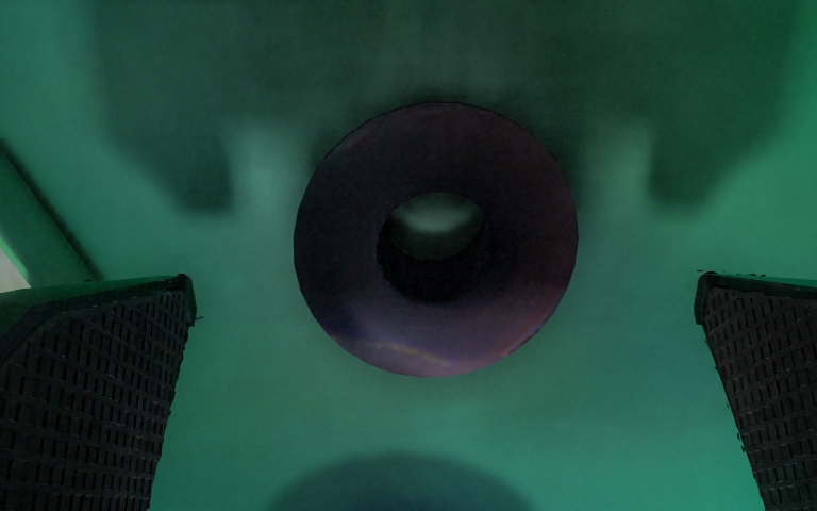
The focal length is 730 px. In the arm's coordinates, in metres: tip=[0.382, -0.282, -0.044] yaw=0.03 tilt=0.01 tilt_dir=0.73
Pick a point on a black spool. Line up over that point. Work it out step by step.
Black spool: at (506, 300)
Going straight down, the gripper lands at: (425, 217)
Error right in the picture ≈ 0.009 m
Error up in the picture ≈ -0.005 m
Picture right, in the arm's axes = (cos(yaw), sin(yaw)) = (cos(0.03), sin(0.03)) = (1.000, 0.030)
Picture up, in the arm's axes = (-sin(yaw), cos(yaw)) = (-0.030, 1.000)
Move = error right × picture right + error up × picture up = 0.009 × (1.000, 0.030) + (-0.005) × (-0.030, 1.000) = (0.009, -0.005) m
New position = tip + move = (0.382, -0.282) + (0.009, -0.005) = (0.391, -0.287) m
Length of the move = √(0.009² + (-0.005)²) = 0.010 m
Lined up before the move (within 0.02 m)? 0.010 < 0.02, so yes
